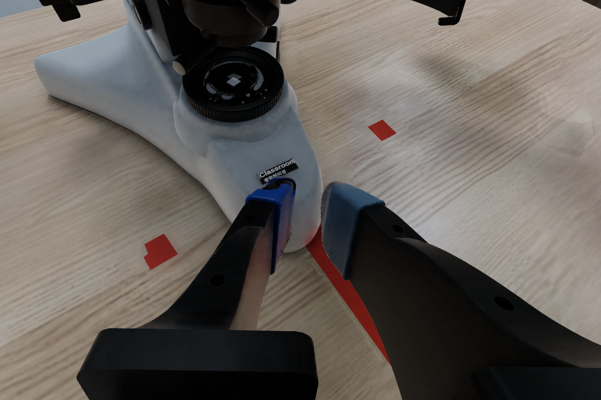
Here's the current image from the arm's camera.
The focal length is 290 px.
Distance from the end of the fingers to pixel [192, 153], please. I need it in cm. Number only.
11.2
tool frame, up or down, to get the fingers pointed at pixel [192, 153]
down
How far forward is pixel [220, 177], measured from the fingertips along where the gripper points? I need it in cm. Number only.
5.7
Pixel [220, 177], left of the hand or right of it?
left
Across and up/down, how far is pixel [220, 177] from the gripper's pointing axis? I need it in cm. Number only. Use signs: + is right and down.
-4.3, 3.1
